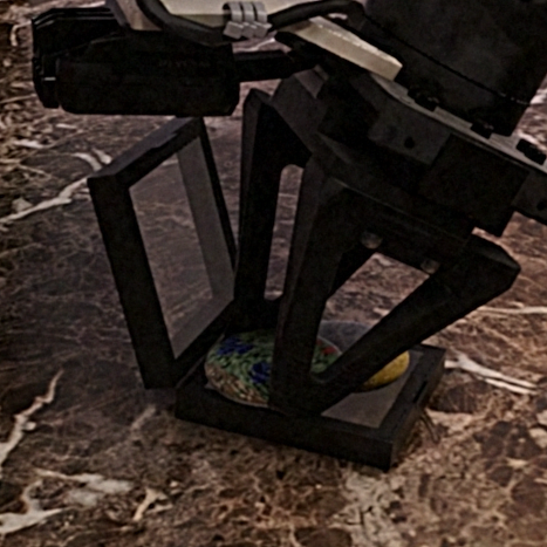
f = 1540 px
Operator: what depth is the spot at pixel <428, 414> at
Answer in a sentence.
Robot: As far as I can tell, the spot at pixel <428, 414> is 0.492 meters from the camera.
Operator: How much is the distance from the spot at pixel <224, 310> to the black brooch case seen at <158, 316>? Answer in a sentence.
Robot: The black brooch case seen at <158, 316> lies at a distance from the spot at pixel <224, 310> of about 0.047 meters.
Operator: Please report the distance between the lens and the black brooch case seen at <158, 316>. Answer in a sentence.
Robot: The camera's distance to the black brooch case seen at <158, 316> comes out to 0.468 meters.
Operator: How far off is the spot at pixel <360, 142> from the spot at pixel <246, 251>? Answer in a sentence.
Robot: The spot at pixel <246, 251> and the spot at pixel <360, 142> sit about 0.069 meters from each other.
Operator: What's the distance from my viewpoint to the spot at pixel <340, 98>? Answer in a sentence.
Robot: Along the camera's viewing axis, the spot at pixel <340, 98> is 0.437 meters out.
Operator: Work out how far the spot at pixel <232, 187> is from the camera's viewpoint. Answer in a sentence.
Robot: Measured from the camera, the spot at pixel <232, 187> is 0.664 meters away.
